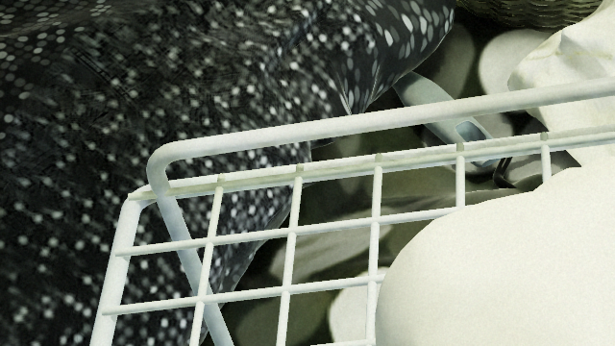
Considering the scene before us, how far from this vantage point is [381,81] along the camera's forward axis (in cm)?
111.1

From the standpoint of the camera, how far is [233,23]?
3.496 feet

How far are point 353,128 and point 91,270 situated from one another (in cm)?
38.5

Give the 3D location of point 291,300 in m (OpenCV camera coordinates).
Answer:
(-0.009, 0.070, 1.015)

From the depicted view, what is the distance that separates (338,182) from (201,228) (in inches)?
5.41

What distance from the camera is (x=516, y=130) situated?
1121 millimetres

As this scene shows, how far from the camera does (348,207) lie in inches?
42.58

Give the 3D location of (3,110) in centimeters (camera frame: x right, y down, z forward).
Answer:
(-16.2, -3.4, 99.0)

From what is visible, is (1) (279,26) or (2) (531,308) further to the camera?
(1) (279,26)

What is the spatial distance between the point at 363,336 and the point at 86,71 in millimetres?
208

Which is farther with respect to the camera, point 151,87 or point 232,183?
point 151,87

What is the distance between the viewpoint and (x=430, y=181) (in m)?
1.099

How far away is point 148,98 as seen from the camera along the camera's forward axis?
1.006 meters

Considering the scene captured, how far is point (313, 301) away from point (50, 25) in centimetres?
21.5

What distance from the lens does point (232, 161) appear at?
3.275 ft

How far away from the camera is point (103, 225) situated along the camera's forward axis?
3.134 feet

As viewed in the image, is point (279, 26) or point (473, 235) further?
point (279, 26)

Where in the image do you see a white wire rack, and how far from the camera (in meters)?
(256, 177), 0.599 meters
